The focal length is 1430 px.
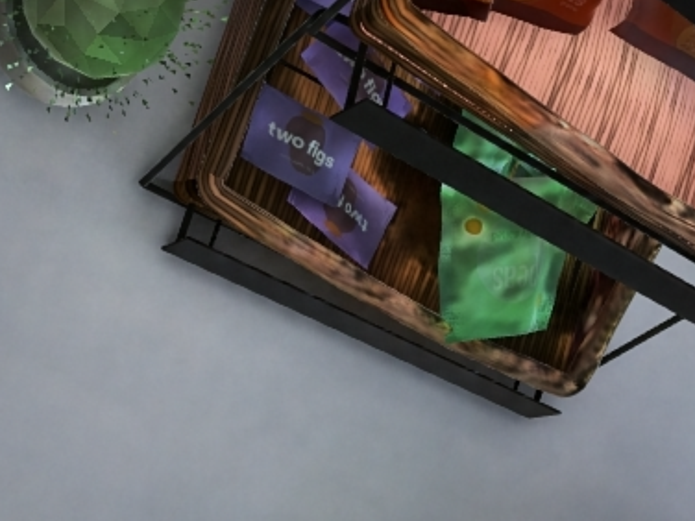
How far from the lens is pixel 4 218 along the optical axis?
29.80 inches

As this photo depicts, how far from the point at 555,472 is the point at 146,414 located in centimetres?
30.7

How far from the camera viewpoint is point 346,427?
0.867 m

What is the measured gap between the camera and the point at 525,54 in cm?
74.6

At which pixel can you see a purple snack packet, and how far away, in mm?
(363,204), 858 mm

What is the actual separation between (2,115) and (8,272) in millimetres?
85

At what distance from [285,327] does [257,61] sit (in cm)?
16.2

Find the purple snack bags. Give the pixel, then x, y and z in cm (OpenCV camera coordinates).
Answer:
(287,148), at (-3.4, -6.4, 81.5)

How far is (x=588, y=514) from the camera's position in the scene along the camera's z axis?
0.972 m

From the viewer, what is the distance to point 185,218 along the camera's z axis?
802mm

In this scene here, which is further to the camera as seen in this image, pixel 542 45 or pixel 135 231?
pixel 135 231

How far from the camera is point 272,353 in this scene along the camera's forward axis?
33.19 inches

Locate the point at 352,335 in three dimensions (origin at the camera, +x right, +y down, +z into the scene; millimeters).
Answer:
(3, 46, 869)

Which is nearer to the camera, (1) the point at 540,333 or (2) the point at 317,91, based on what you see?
(2) the point at 317,91

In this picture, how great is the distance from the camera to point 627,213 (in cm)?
79.2

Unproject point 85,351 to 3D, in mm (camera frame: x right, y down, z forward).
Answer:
(-143, 50, 775)

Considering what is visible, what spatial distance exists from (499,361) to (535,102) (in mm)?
229

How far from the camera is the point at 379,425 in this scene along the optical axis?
88.1 centimetres

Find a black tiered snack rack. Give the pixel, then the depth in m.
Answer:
(612,259), 0.770 m

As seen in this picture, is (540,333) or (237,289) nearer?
(237,289)
